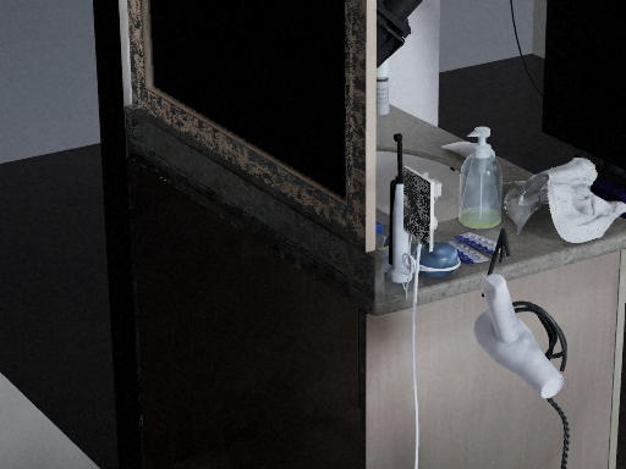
Estimate the camera's range to point (180, 264).
13.1 feet.

camera-to-white towel at (593, 219) minus camera-to-hair dryer at (501, 323)?
1.6 feet.

Distance of the countertop at (369, 276) from the lens?
10.2 feet.

Say the depth of point (187, 163).
11.9 feet.

How far is the clear soap pump bottle at (479, 182) from me, looking through this camera?
11.1 feet.

How far off is point (349, 364) from whoever took this picture?
14.1 feet.

camera to point (162, 290) distance pls
13.0 feet.

what depth is point (301, 142) at
10.6 feet.

